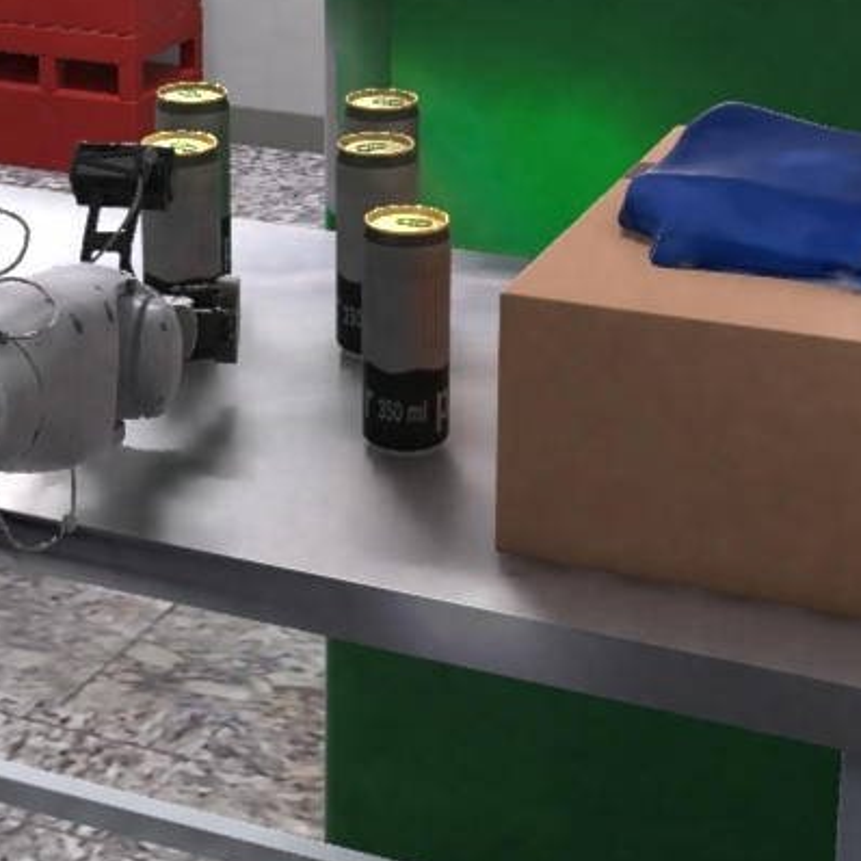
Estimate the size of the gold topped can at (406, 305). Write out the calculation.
Real size ≈ 16.2 cm
Edges: (406, 205), (406, 455)
Size in the image = 455 - 205 = 250 px
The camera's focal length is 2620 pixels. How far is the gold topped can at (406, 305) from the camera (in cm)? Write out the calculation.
Distance from the camera = focal length * real size / size in the image = 2620 * 16.2 / 250 = 169.8 cm
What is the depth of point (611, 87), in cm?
228.5
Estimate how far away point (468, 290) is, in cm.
200.8
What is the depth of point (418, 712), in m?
2.517
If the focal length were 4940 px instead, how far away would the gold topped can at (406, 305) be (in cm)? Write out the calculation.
Distance from the camera = focal length * real size / size in the image = 4940 * 16.2 / 250 = 320.1 cm
